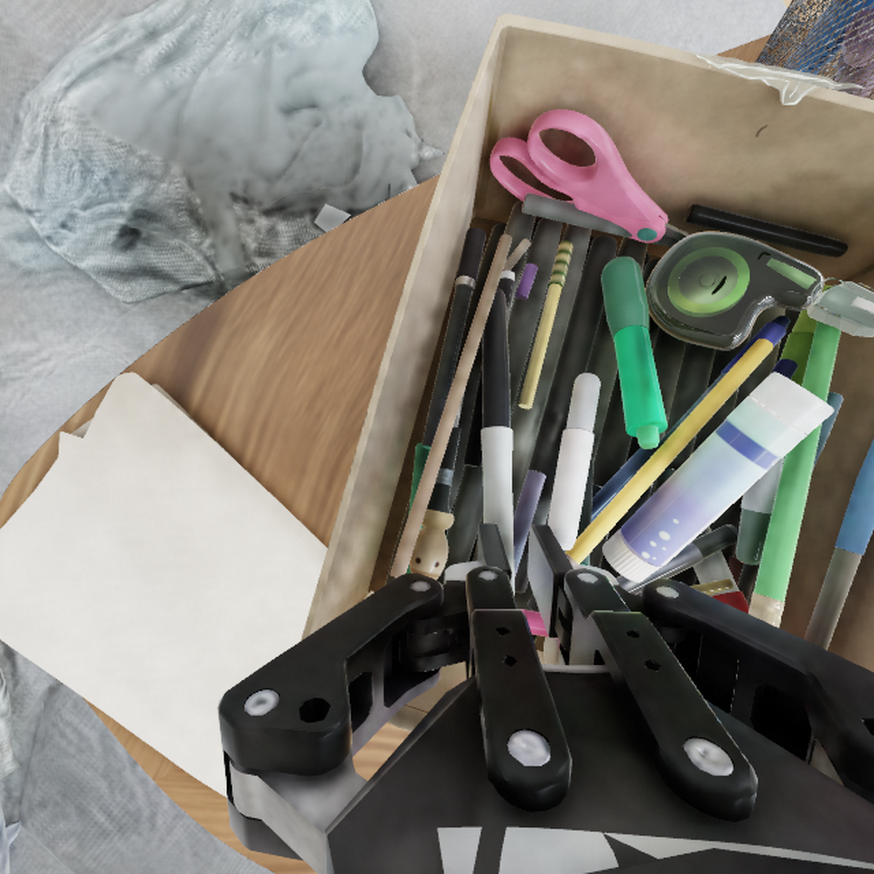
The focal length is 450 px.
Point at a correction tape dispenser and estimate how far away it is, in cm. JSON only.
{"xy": [686, 305], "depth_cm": 19.4}
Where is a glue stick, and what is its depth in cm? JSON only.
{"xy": [728, 452], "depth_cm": 15.9}
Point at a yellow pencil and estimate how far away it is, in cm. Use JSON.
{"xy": [680, 434], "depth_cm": 17.8}
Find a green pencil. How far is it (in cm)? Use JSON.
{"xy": [766, 589], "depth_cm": 16.5}
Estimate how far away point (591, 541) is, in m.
0.17
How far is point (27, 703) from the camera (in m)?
0.64
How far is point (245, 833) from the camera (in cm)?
7.9
